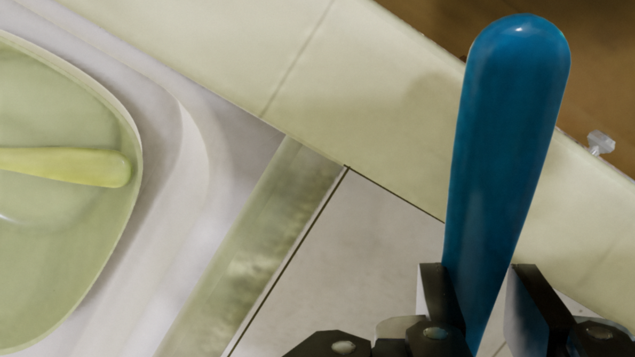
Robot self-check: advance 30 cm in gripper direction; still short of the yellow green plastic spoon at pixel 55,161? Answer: no
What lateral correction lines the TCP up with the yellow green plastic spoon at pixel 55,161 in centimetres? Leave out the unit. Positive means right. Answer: -20.3
